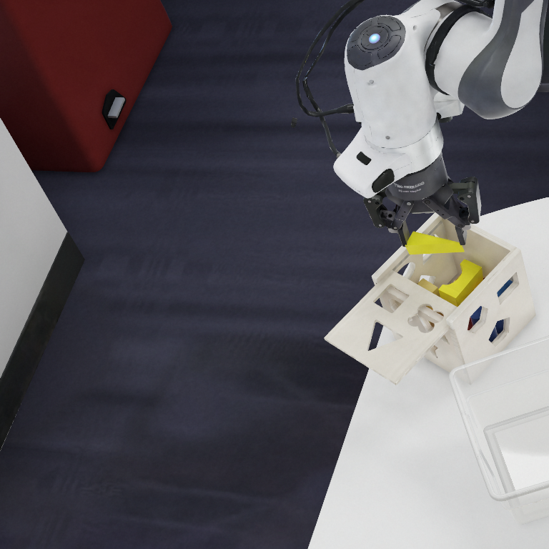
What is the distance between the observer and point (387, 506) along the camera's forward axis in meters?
1.769

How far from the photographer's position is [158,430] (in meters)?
2.905

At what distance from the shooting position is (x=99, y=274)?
3.239m

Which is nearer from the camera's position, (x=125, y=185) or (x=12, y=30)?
(x=12, y=30)

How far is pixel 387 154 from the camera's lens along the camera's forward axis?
5.241 feet

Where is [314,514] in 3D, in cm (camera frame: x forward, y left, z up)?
(267.3, -7.6, -46.1)

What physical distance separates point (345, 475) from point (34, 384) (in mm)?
1411

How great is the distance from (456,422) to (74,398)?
54.37 inches

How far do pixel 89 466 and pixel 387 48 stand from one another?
161.8 centimetres

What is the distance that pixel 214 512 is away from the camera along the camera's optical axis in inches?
107.81

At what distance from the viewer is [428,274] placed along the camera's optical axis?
6.251 ft

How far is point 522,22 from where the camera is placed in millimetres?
1487

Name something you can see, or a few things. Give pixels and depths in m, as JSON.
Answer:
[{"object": "yellow block", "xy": [435, 243], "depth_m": 1.768}, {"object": "wooden shape sorter cube", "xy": [387, 359], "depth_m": 1.750}]

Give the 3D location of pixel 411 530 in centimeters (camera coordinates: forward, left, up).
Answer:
(173.8, -17.1, -32.0)

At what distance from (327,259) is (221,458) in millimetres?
530

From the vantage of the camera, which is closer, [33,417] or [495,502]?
[495,502]

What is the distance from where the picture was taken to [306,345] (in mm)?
2936
